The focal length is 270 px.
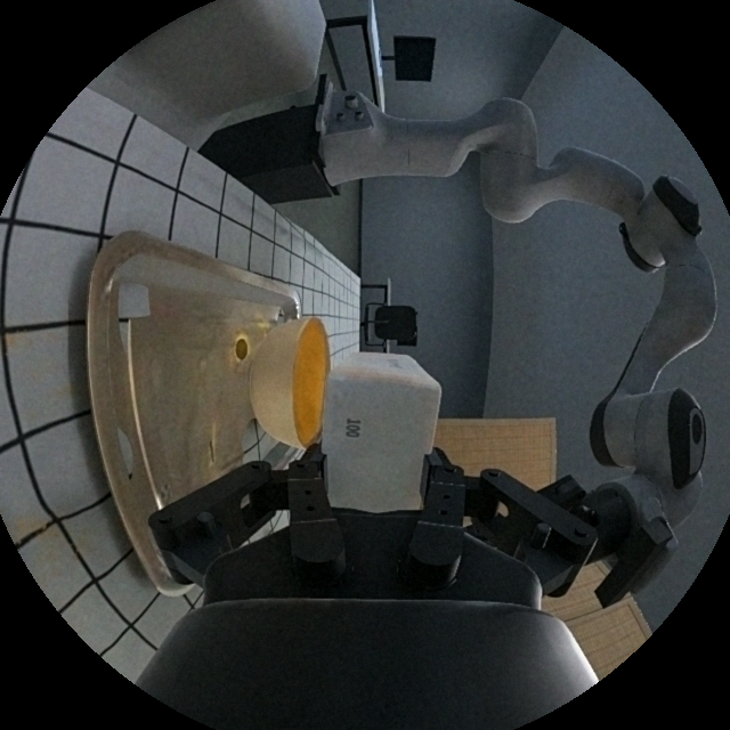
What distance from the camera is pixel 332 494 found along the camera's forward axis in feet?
0.411

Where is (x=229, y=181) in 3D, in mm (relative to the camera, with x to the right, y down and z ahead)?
(-103, -140, 157)

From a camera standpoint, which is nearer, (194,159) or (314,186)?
(194,159)

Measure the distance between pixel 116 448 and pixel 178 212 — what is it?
0.430 ft

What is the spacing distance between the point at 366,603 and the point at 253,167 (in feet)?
1.675

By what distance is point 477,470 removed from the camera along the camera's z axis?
1142mm

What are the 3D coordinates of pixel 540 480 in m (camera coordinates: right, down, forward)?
(0.879, 0.582, 1.081)

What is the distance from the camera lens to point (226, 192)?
15.6 centimetres

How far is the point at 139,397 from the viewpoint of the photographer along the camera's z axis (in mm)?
104

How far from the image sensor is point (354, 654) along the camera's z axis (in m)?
0.014

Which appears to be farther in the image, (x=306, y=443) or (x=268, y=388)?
(x=306, y=443)

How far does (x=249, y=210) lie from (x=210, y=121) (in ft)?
0.855

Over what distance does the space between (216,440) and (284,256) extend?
0.209 metres

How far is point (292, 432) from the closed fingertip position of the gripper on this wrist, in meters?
0.072

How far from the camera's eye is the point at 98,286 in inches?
2.52

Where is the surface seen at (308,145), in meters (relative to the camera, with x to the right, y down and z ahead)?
(-0.089, -0.348, 0.325)

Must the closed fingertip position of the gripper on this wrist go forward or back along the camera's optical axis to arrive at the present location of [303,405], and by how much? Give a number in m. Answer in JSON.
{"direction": "forward", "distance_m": 0.084}

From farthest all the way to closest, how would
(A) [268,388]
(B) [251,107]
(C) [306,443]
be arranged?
(B) [251,107]
(C) [306,443]
(A) [268,388]

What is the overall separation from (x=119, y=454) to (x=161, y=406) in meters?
0.047

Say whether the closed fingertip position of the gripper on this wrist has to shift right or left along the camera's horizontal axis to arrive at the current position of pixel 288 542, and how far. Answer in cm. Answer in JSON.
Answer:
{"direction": "left", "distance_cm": 2.6}

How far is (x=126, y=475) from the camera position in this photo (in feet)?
0.253

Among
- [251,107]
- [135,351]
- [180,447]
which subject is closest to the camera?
[135,351]

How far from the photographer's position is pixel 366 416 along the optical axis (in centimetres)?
11.9

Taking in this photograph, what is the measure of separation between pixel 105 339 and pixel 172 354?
58mm

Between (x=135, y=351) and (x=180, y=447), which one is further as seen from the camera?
(x=180, y=447)

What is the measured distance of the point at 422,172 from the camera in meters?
0.381

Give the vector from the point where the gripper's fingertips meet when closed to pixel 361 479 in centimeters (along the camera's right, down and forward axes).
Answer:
(-0.8, 0.5, -2.1)
